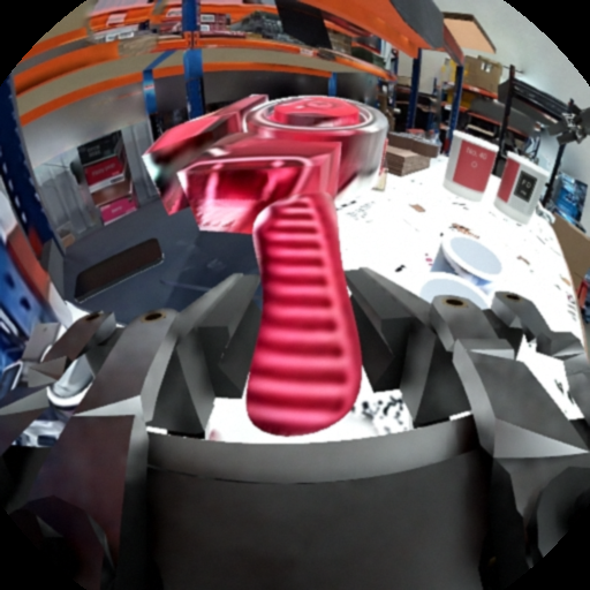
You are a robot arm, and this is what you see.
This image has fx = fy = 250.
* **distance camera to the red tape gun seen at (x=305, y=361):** 74 millimetres
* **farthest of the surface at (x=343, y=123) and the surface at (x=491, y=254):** the surface at (x=491, y=254)
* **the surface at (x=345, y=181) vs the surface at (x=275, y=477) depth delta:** 127 millimetres
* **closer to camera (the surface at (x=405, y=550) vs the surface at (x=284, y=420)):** the surface at (x=405, y=550)
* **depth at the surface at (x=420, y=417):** 48 millimetres
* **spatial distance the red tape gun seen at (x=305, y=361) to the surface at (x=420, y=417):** 38 millimetres
